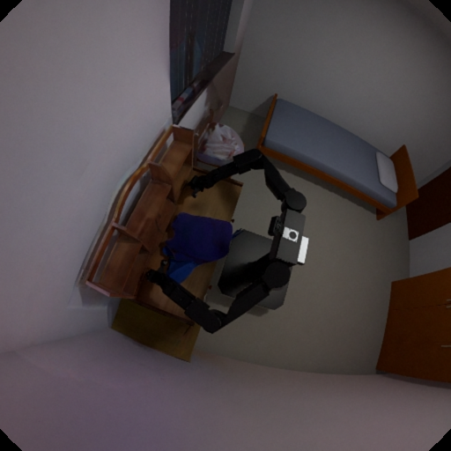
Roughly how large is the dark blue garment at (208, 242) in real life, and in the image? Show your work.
Real span ~ 32.2 cm
Edges: (174, 235), (228, 246)
Span in pixels = sqrt((228 - 174)**2 + (246 - 235)**2) = 55 px
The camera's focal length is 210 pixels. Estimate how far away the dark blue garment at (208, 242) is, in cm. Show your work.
Distance from the camera = focal length * real span / span in pixels = 210 * 32.2 / 55 = 122.9 cm
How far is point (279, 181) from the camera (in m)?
1.09
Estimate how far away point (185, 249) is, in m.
1.14
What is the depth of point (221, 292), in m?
1.66
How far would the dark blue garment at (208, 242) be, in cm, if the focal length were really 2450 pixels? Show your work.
Distance from the camera = focal length * real span / span in pixels = 2450 * 32.2 / 55 = 1434.4 cm
